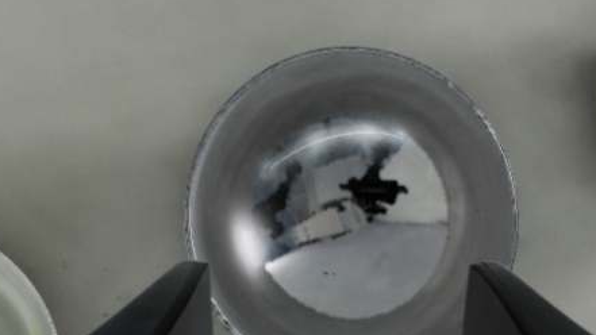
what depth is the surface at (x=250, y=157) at That's 29.3 cm.
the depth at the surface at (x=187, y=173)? That's 31.3 cm.
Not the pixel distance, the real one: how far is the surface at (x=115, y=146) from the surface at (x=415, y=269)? ~15.4 cm
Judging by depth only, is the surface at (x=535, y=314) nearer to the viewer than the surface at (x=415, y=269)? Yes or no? Yes.
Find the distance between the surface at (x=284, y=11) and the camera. It's roughly 33.2 cm from the lens.
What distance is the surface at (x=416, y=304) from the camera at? I'd estimate 29.0 cm.
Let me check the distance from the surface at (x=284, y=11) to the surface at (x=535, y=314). About 26.3 cm apart.
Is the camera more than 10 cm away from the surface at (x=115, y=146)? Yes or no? Yes.
